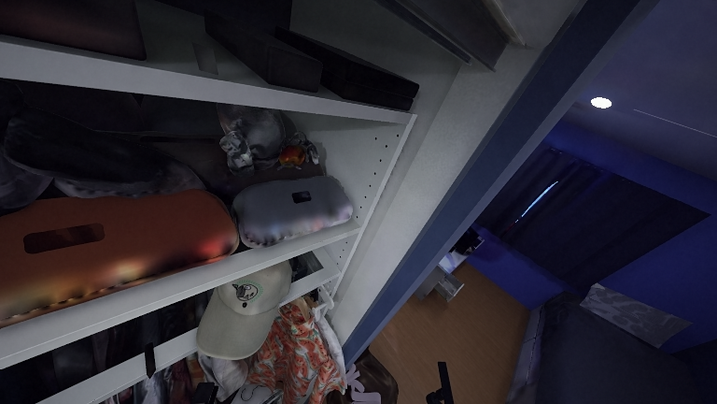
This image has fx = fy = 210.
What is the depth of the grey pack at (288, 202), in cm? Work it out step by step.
Actual size ≈ 12.2 cm
Edge pixels: (281, 179), (299, 236)
Apparent size = √((299 − 281)² + (236 − 179)²) = 60 px
Distance from the camera = focal length × actual size / apparent size = 210 × 12.2 / 60 = 42.7 cm
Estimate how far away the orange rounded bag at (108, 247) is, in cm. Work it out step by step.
Actual size ≈ 12.3 cm
Edge pixels: (93, 198), (122, 290)
Apparent size = √((122 − 93)² + (290 − 198)²) = 96 px
Distance from the camera = focal length × actual size / apparent size = 210 × 12.3 / 96 = 26.9 cm
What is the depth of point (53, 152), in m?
0.224
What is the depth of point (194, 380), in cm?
59.9
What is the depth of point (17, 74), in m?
0.115
